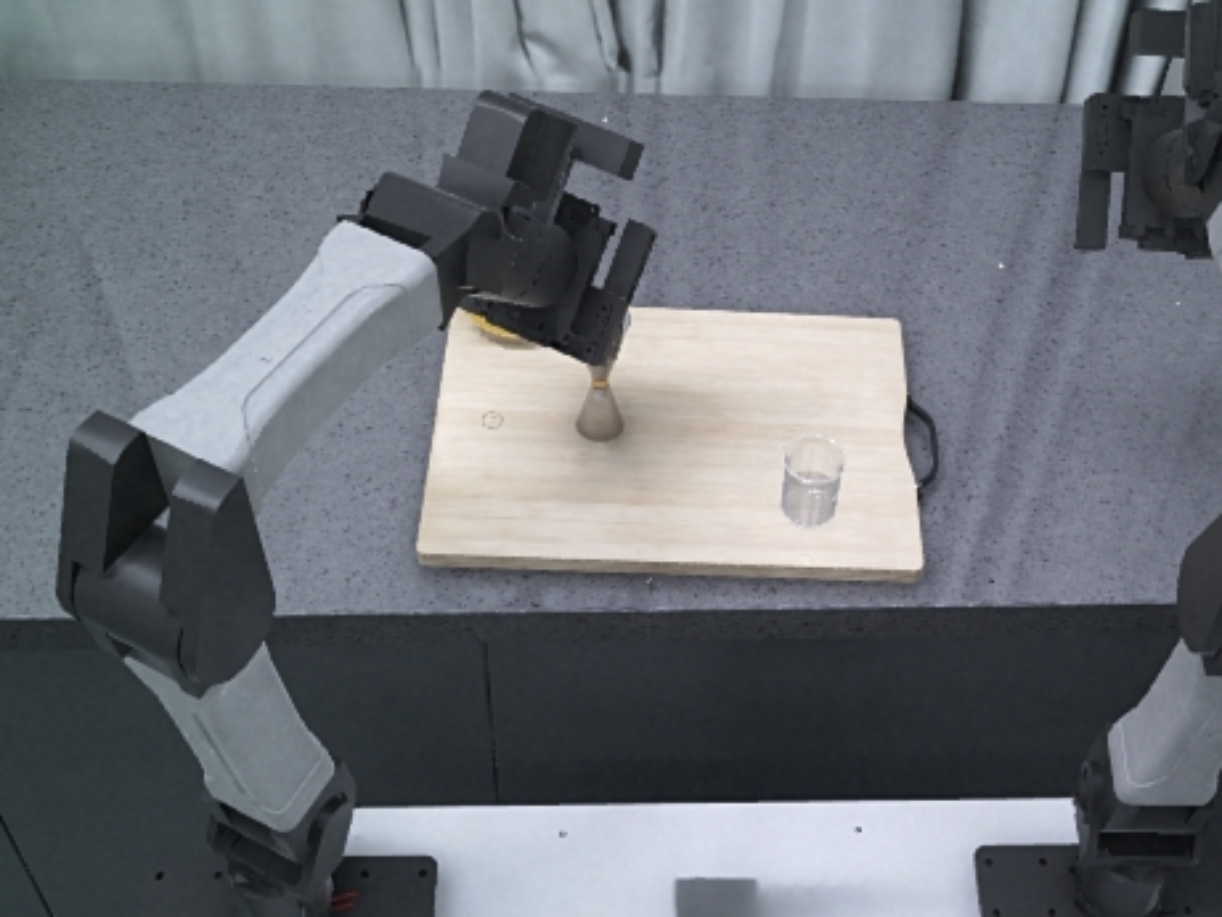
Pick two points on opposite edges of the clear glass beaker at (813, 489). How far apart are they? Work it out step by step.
Actual size ≈ 7.2 cm
Edges: (813, 434), (813, 529)
Size in the image = 529 - 434 = 95 px
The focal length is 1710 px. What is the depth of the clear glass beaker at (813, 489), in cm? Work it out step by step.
Distance from the camera = focal length × actual size / size in the image = 1710 × 7.2 / 95 = 129.6 cm
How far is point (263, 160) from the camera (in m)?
1.554
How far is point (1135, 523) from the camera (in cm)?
135.7
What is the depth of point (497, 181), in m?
1.004
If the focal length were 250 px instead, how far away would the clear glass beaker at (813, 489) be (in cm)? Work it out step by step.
Distance from the camera = focal length × actual size / size in the image = 250 × 7.2 / 95 = 18.9 cm
